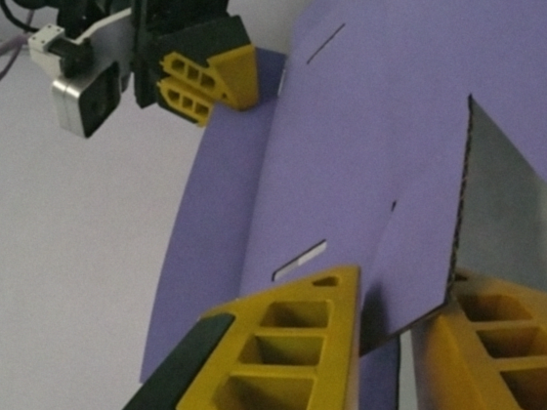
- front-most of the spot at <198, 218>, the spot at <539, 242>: The spot at <539, 242>.
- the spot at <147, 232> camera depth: 0.597 m.
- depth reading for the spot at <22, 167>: 0.622 m.
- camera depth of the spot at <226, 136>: 0.244 m.
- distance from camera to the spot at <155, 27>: 0.252 m.
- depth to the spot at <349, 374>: 0.049 m.
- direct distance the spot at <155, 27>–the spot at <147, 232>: 0.390 m.
